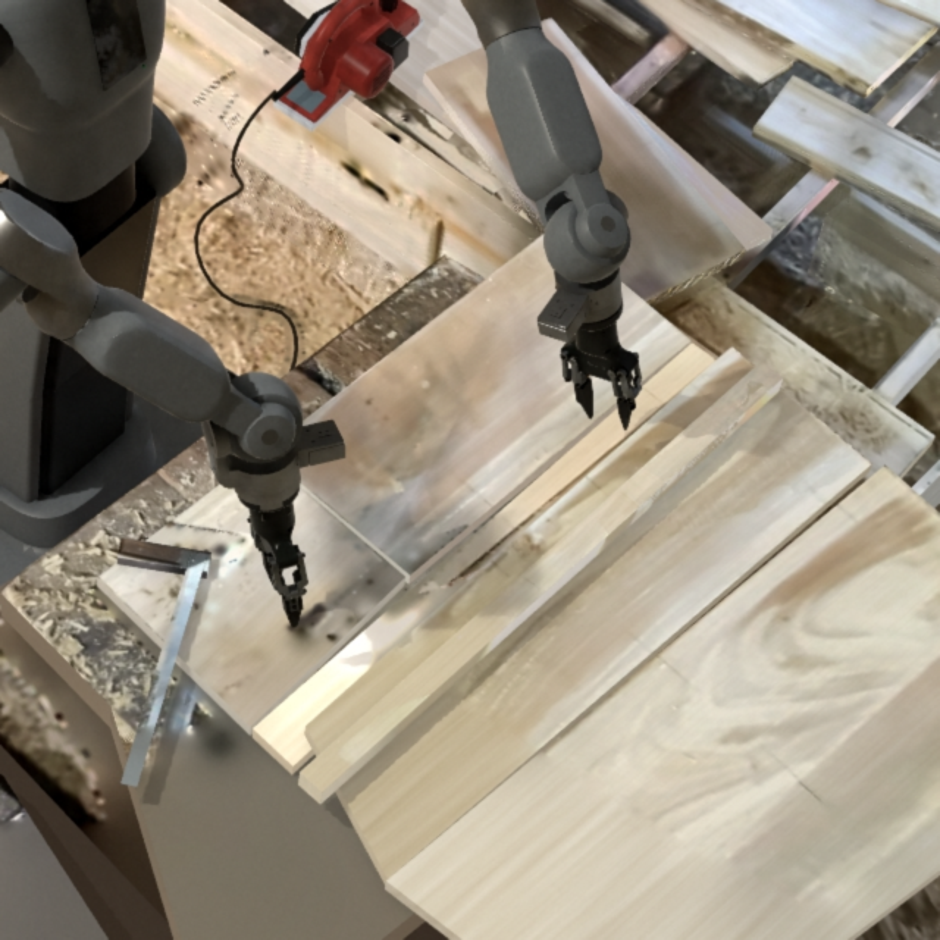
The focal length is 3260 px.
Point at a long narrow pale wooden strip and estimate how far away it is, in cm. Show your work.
Position in the image: (595, 526)
Edges: (528, 568), (552, 594)
Size in pixels = sqrt((552 - 528)^2 + (594 - 568)^2) = 35 px
Actual size: about 4.1 cm
Distance from the camera = focal length * actual size / size in pixels = 3260 * 4.1 / 35 = 381.9 cm
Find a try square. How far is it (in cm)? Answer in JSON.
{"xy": [135, 554], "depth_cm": 378.5}
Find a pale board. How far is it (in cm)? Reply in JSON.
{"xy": [874, 166], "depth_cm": 490.3}
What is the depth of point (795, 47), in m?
4.99
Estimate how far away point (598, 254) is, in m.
3.65
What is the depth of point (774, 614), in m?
3.83
